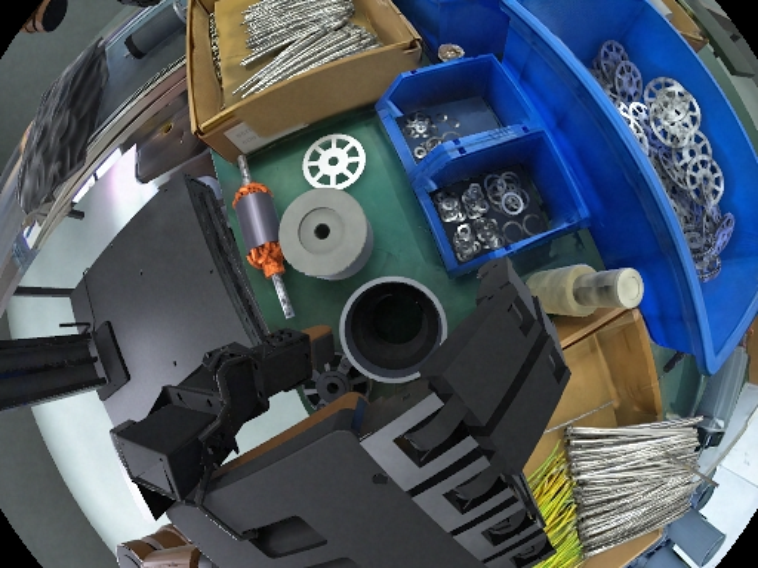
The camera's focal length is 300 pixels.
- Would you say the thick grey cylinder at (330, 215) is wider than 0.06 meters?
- yes
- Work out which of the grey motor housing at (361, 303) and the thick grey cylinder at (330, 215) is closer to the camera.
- the grey motor housing
